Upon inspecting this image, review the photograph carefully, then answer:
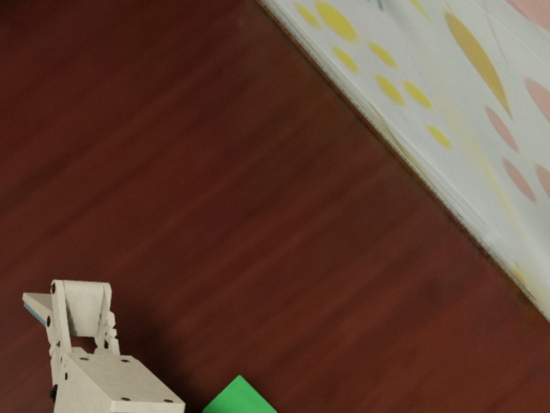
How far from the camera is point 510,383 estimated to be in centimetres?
162.7

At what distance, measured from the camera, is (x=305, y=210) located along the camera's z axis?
64.83 inches

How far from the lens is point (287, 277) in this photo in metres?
1.635

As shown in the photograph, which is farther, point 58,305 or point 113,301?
point 113,301

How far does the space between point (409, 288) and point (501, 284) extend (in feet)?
0.183

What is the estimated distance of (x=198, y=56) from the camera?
1.668m

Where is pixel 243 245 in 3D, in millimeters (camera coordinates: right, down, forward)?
(-19, 23, 1638)

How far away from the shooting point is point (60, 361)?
144.4 cm

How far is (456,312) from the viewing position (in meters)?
1.636

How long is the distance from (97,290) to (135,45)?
24.7cm

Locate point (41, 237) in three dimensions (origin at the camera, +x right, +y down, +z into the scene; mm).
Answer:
(-140, 18, 1631)

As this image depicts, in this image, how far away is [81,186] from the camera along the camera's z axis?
164.1cm

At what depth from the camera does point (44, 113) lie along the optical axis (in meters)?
1.652

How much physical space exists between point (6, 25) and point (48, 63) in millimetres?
36

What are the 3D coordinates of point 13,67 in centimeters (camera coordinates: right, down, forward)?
(-15.9, -8.5, 165.8)

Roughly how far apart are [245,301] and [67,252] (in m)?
0.111

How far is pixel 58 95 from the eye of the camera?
1.655m

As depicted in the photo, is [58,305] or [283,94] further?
[283,94]

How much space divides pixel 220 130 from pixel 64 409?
0.292 meters

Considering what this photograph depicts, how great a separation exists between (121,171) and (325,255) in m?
0.133
